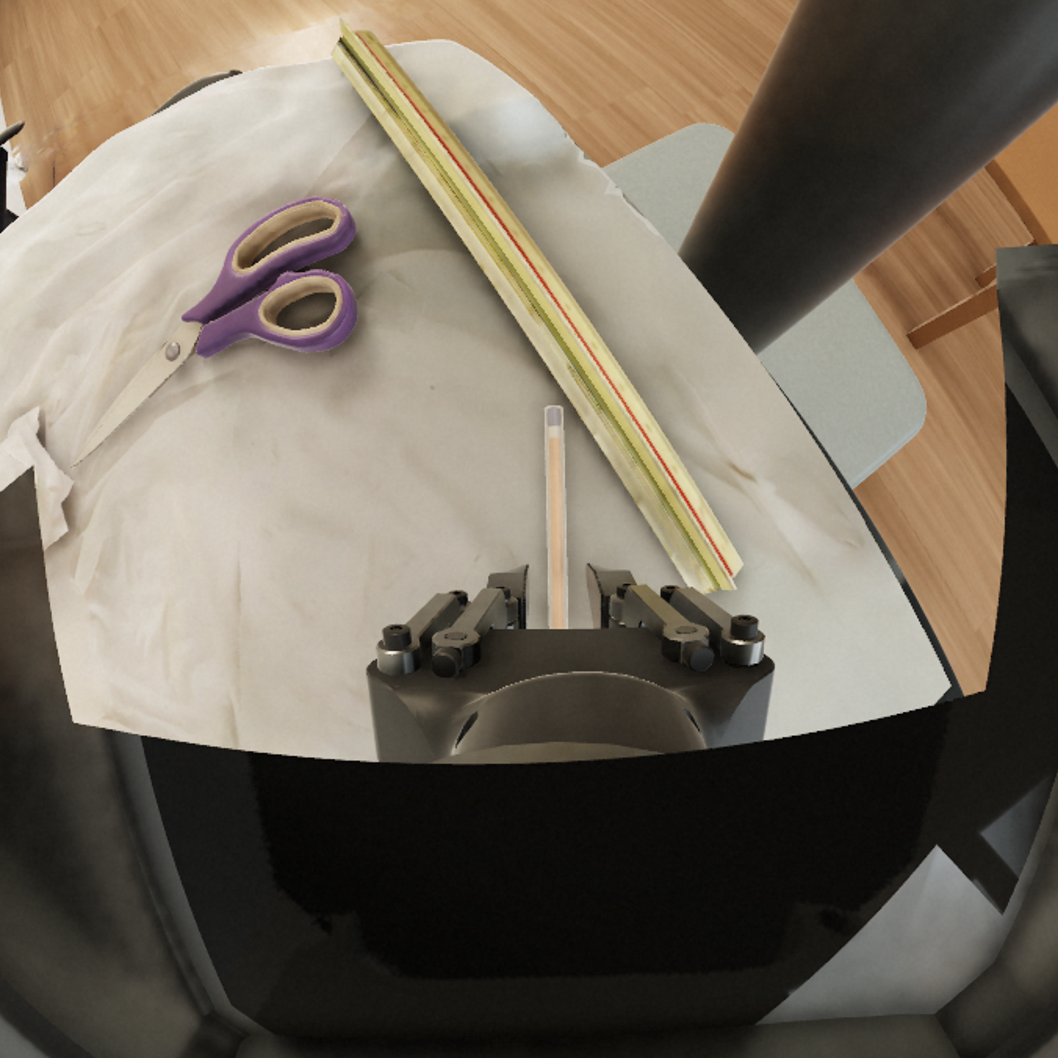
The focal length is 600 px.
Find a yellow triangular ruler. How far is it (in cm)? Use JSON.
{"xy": [559, 346], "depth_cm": 24.0}
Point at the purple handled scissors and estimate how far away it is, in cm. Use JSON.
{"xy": [232, 298], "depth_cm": 24.9}
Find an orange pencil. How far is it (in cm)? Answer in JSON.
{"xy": [559, 529], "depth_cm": 24.1}
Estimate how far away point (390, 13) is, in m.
1.100
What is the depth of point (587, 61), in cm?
107.4
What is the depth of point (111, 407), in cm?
25.2
